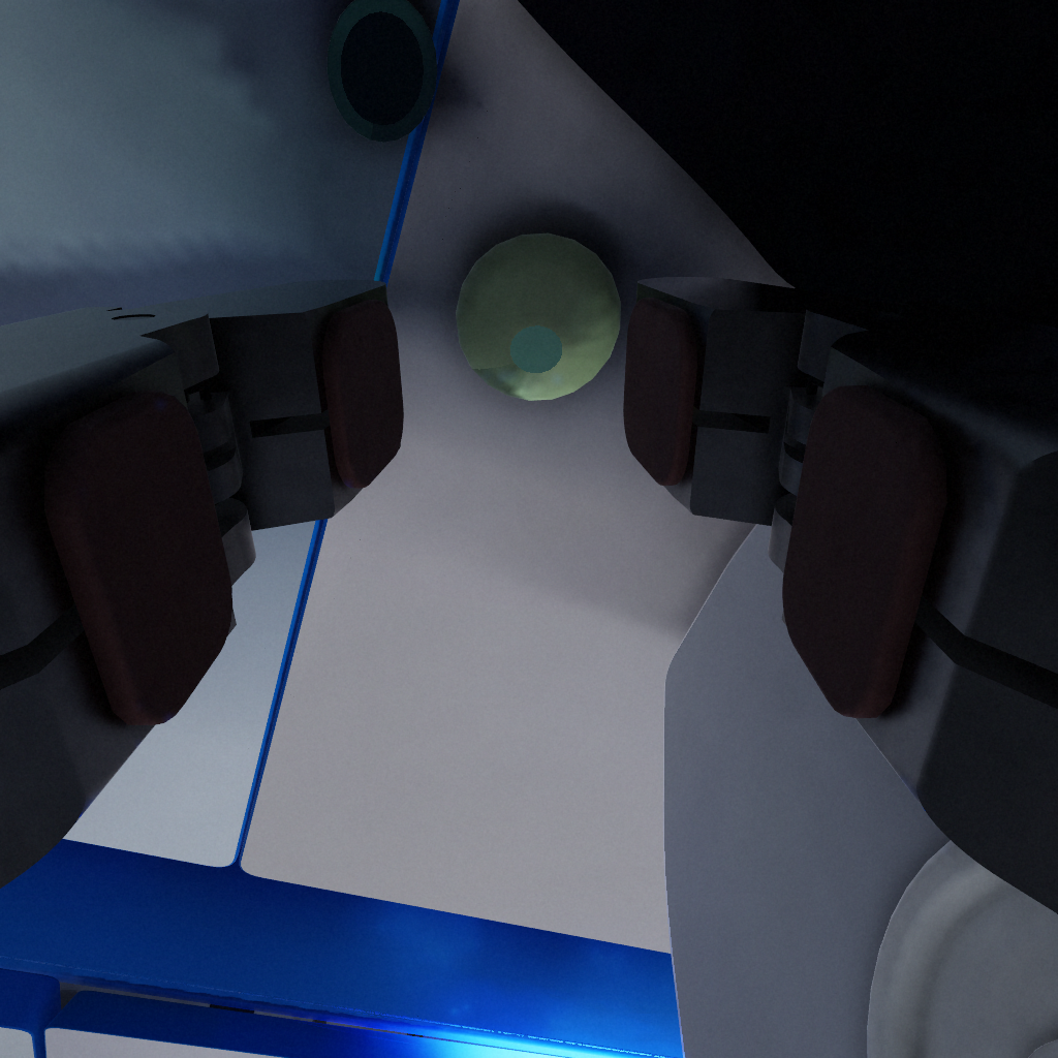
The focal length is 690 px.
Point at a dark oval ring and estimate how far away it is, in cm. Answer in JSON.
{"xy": [369, 48], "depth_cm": 14.3}
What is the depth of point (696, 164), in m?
0.146
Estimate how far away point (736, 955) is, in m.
0.158
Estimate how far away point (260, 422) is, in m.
0.106
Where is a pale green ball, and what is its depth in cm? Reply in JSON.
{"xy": [556, 287], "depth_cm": 15.7}
